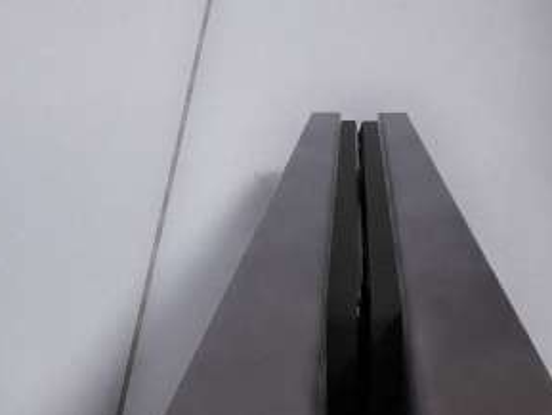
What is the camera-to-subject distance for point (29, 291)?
7.8cm

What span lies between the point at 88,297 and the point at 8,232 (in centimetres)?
1.3

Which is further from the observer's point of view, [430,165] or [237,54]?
[237,54]

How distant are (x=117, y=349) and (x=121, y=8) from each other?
51 millimetres

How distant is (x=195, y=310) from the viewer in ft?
0.28

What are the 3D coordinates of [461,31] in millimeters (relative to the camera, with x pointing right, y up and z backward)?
(31, 29, -89)

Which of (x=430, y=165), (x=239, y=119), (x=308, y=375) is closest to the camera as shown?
(x=308, y=375)

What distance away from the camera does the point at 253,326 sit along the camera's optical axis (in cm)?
3.2

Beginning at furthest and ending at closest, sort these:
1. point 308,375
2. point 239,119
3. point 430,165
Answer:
point 239,119 → point 430,165 → point 308,375

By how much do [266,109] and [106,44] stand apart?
2.5 cm

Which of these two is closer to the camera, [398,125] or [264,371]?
[264,371]

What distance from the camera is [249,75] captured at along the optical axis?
0.09 metres

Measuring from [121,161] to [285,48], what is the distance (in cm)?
3.2

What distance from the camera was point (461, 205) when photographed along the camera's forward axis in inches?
3.23

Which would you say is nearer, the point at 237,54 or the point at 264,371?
the point at 264,371

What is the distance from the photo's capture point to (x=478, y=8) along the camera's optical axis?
9.0 cm

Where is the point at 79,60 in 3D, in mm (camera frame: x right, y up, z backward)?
(-28, 21, -84)

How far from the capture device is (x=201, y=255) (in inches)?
3.40

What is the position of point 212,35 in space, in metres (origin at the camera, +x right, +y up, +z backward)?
(-0.010, 0.029, -0.096)

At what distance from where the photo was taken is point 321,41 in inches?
3.64

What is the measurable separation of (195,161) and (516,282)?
0.05 metres

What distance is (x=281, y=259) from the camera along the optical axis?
0.04m
